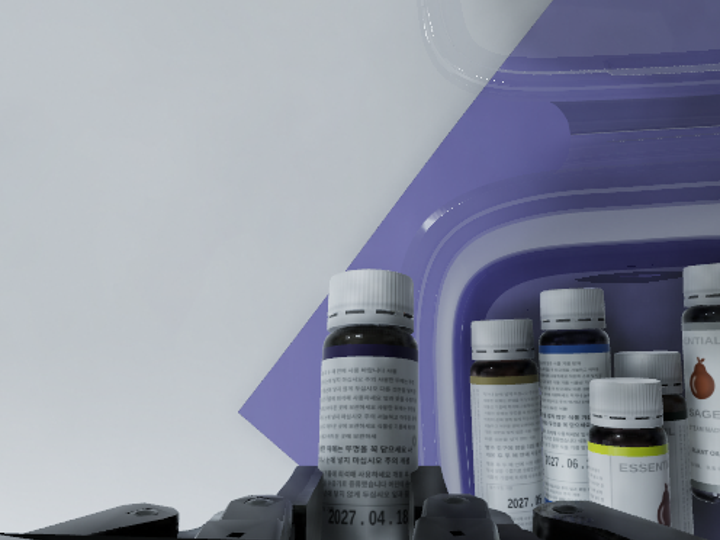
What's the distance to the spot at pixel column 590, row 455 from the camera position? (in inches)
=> 8.2 inches
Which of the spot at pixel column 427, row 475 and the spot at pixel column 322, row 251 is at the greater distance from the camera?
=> The spot at pixel column 322, row 251
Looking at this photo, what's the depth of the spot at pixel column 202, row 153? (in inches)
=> 11.1 inches
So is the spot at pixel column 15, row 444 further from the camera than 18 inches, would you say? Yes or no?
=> No
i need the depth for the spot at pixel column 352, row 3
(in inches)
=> 10.9 inches
